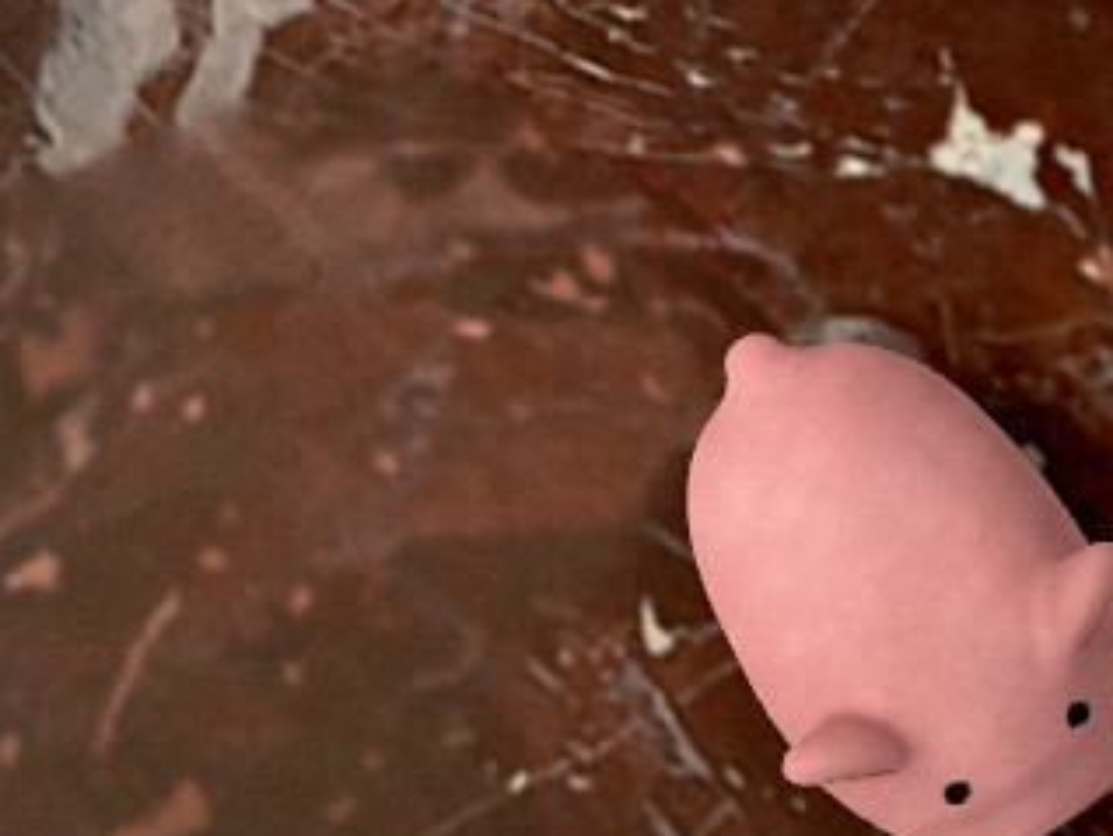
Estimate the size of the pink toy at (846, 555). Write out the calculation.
Real size ≈ 4.5 cm
Edges: (710, 419), (1094, 803)
Size in the image = √((1094 − 710)² + (803 − 419)²) = 543 px
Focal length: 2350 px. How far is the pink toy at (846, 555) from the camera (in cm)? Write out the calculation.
Distance from the camera = focal length × real size / size in the image = 2350 × 4.5 / 543 = 19.5 cm
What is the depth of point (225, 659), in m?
0.221
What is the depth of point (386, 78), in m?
0.228
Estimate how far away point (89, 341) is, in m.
0.227
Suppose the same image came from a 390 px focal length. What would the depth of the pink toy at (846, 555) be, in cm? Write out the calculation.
Distance from the camera = focal length × real size / size in the image = 390 × 4.5 / 543 = 3.2 cm
